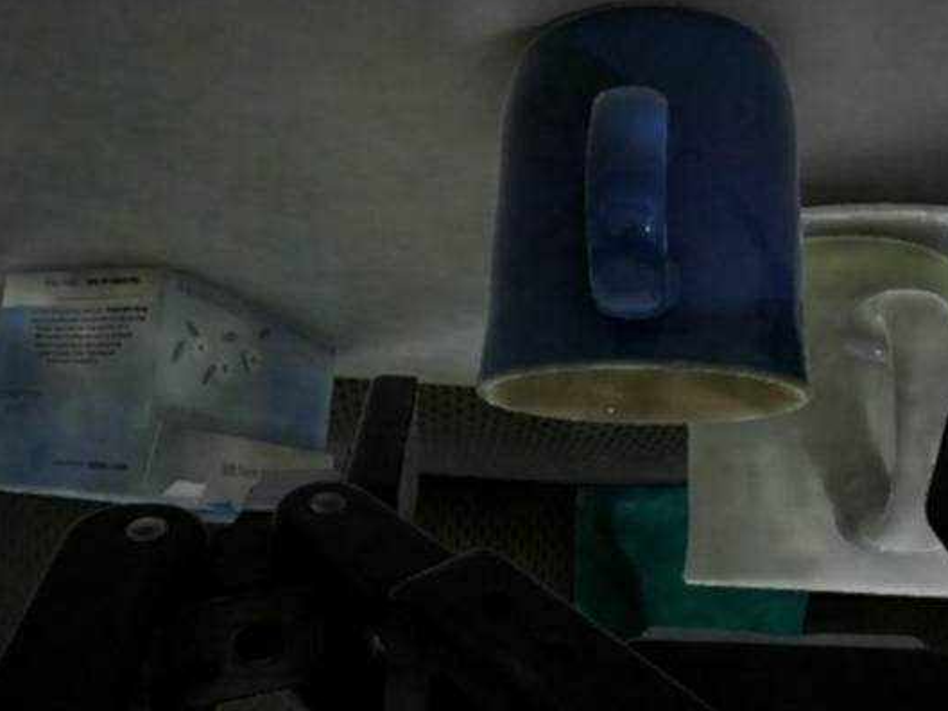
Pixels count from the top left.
10cm forward along the gripper axis — would that still leave it short of pixel (x=253, y=321)? -> Yes.
Which way should the end effector shift to line up with pixel (x=538, y=185), left or right? Tell me briefly. -> Left.
What's the approach distance from the fingertips to pixel (x=538, y=185) (centimetres)? Tell me briefly. -> Approx. 1.4cm.
Relative to the claw's center line in the wrist camera, how far up or down is pixel (x=538, y=185) (centimetres)? Tell me briefly. -> 3.6cm up.
In order to align with pixel (x=253, y=321), should the arm translate left or right? Tell me briefly. -> It's left for pixel (x=253, y=321).
